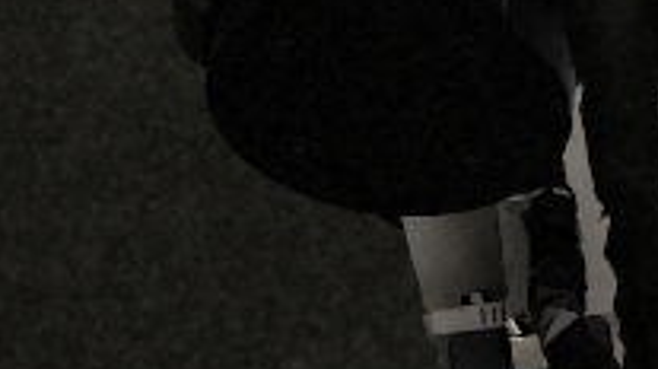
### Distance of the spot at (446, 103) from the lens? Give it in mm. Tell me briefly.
The spot at (446, 103) sits 359 millimeters from the camera.

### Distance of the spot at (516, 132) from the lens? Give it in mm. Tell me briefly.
The spot at (516, 132) sits 363 millimeters from the camera.

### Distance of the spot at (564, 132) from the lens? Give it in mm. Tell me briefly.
The spot at (564, 132) sits 361 millimeters from the camera.

